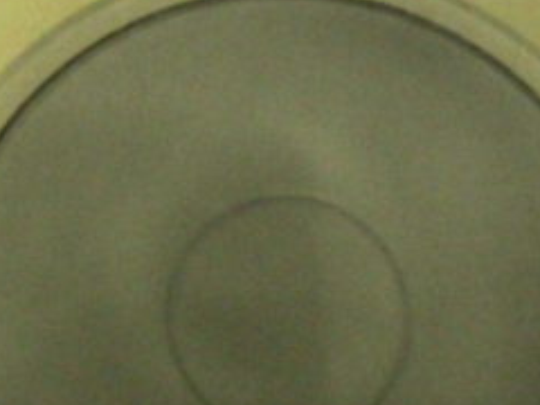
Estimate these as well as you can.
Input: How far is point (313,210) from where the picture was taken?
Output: 82 mm, roughly.
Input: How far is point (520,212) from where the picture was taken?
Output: 83 mm, roughly.
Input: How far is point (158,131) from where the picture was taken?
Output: 82 mm, roughly.
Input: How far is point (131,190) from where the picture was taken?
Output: 81 mm, roughly.
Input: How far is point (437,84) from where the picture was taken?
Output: 85 mm, roughly.
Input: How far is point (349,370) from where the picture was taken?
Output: 78 mm, roughly.
